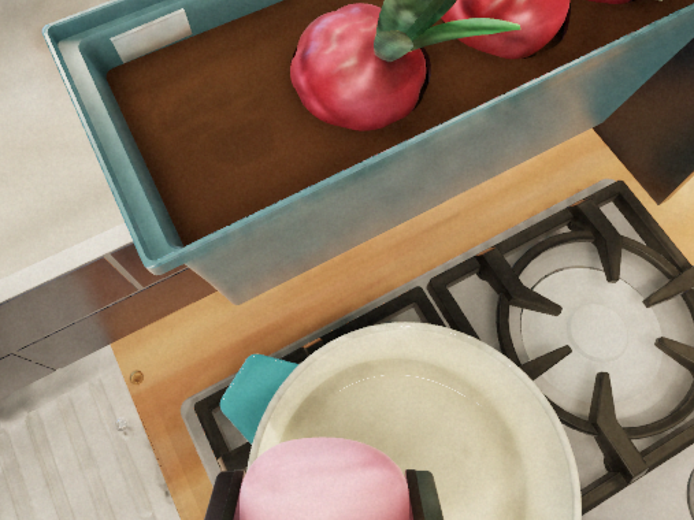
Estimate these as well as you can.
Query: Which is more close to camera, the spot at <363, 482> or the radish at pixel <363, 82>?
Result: spot at <363, 482>
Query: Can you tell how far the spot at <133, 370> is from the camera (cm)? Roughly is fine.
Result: 32
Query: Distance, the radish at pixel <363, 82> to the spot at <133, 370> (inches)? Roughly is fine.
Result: 8
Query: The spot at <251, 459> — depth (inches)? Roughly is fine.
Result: 8
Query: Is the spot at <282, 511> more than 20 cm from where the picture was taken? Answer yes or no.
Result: No
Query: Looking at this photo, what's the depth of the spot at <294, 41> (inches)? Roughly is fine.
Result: 9
